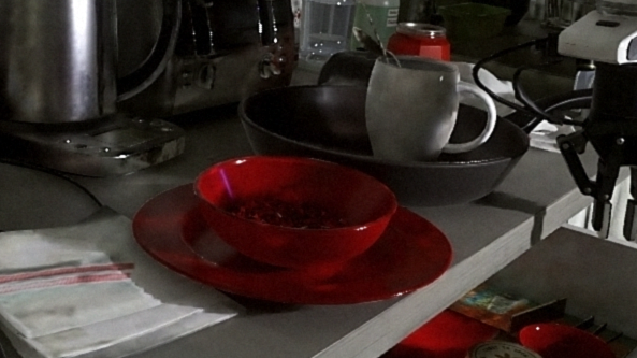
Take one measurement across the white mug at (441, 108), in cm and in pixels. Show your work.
Physical span ~ 13.7 cm
Edges: (365, 108), (494, 108)
Span in the image = 494 - 365 = 129 px
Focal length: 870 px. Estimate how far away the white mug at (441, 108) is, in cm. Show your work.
Depth = focal length * physical span / span in the image = 870 * 13.7 / 129 = 92.4 cm
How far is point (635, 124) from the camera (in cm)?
81.2
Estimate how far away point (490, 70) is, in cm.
167.5
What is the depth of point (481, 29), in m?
1.912
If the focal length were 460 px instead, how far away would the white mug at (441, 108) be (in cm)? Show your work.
Depth = focal length * physical span / span in the image = 460 * 13.7 / 129 = 48.9 cm
